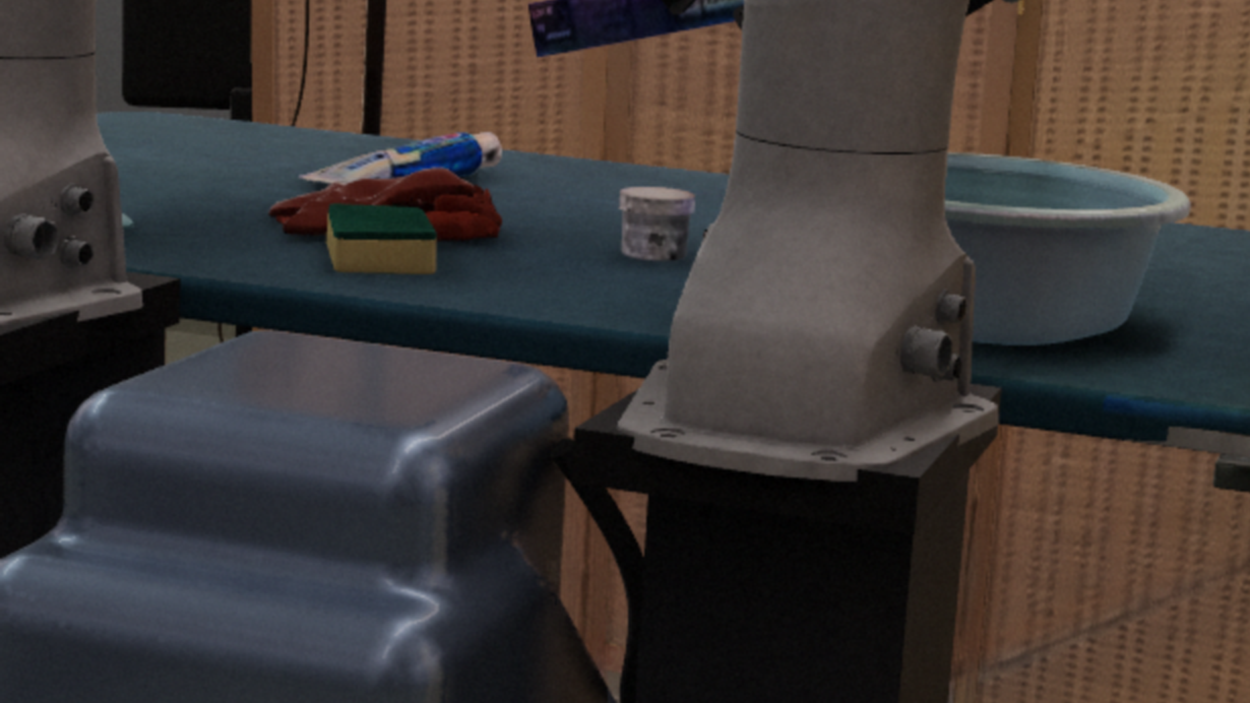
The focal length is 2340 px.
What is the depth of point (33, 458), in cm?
130.0
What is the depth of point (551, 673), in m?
1.242
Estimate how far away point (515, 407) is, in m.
1.221
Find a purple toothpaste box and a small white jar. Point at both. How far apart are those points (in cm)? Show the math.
Purple toothpaste box: at (592, 11), depth ~ 169.1 cm
Small white jar: at (657, 234), depth ~ 169.1 cm
Gap across the image ~ 16.8 cm
Depth gap = 169.1 - 169.1 = 0.0 cm
Straight-line distance = sqrt(gap across the image**2 + depth gap**2) = sqrt(16.8**2 + 0.0**2) = 16.8 cm
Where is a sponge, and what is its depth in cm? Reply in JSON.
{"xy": [403, 244], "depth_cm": 158.2}
